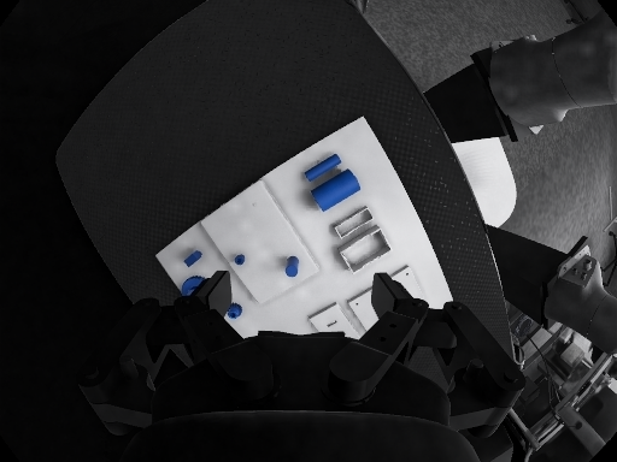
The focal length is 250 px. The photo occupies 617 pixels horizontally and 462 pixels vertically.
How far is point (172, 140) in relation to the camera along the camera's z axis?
0.330m

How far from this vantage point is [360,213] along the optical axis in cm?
35.3

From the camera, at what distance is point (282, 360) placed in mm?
70

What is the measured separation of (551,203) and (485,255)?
1571mm

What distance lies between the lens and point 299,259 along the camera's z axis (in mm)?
353

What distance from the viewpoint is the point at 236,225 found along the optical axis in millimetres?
341

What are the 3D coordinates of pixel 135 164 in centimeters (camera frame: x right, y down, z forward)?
(-27.8, -10.8, 33.5)

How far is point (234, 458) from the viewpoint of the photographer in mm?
19

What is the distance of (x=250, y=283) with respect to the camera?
0.360 m

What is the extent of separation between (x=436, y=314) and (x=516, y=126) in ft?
1.407

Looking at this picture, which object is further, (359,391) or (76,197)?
(76,197)

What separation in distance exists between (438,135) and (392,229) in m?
0.164

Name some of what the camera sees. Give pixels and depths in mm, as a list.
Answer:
- thin blue cylinder (331, 159): 322 mm
- thick blue cylinder (331, 188): 314 mm

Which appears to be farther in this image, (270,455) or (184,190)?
(184,190)

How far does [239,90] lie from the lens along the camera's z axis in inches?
12.50

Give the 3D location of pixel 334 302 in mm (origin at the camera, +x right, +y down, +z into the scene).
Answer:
(40, 111, 384)

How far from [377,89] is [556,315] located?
62.7cm

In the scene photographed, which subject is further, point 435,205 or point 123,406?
point 435,205
